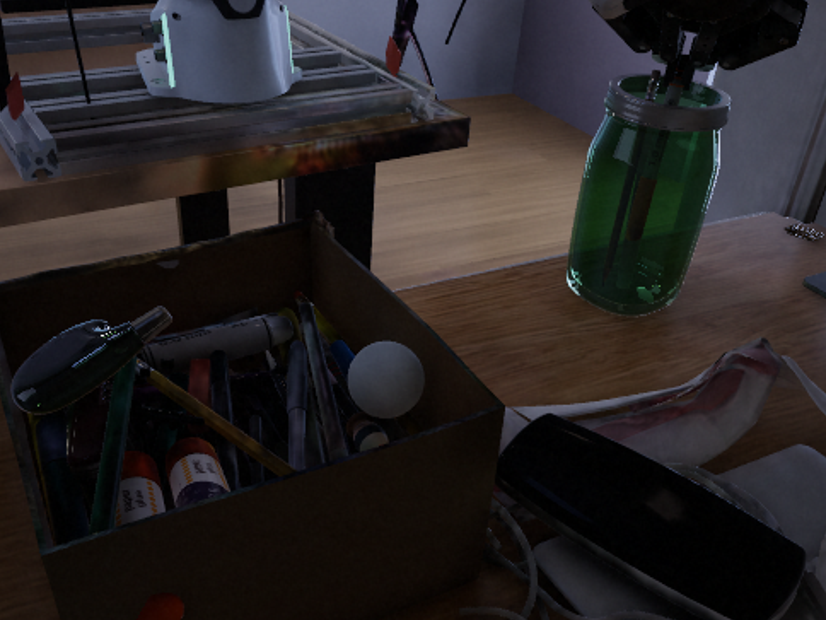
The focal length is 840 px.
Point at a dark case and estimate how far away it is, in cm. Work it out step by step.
Position in the image: (644, 508)
Endpoints: (509, 442), (791, 604)
Apparent size = sqrt((791 - 509)^2 + (604 - 442)^2) = 325 px
Actual size: about 16.5 cm
Distance = focal length * actual size / apparent size = 840 * 16.5 / 325 = 42.6 cm
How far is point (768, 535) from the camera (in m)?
0.415
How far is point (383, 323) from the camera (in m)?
0.473
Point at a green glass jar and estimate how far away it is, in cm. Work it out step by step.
Position in the image: (652, 163)
Endpoints: (582, 176), (706, 211)
Apparent size = sqrt((706 - 582)^2 + (211 - 176)^2) = 129 px
Actual size: about 9.7 cm
Distance = focal length * actual size / apparent size = 840 * 9.7 / 129 = 63.2 cm
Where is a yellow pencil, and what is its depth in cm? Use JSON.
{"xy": [210, 417], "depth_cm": 43.1}
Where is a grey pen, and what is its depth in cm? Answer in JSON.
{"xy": [330, 421], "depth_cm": 43.6}
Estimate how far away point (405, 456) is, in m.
0.358
